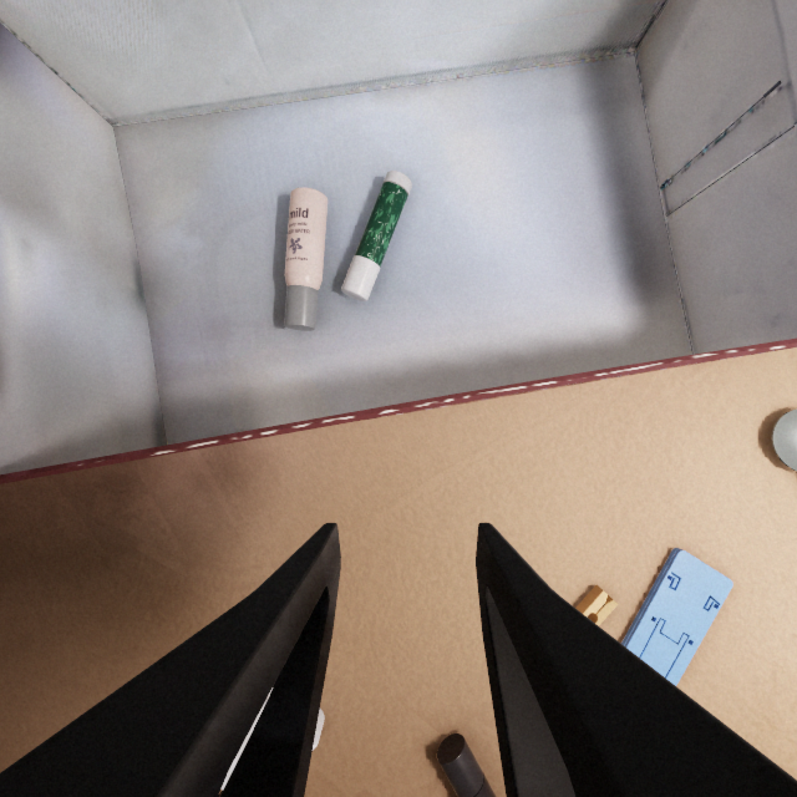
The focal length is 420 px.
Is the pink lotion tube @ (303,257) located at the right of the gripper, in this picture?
No.
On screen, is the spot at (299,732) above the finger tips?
No.
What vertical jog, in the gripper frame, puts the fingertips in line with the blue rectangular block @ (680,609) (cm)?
down by 12.8
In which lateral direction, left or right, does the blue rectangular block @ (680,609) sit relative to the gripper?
right
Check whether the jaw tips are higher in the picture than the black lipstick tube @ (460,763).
Yes.
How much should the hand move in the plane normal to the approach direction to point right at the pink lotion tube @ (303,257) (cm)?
left by 5.6 and up by 5.3
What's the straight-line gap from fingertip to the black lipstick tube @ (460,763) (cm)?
19.0
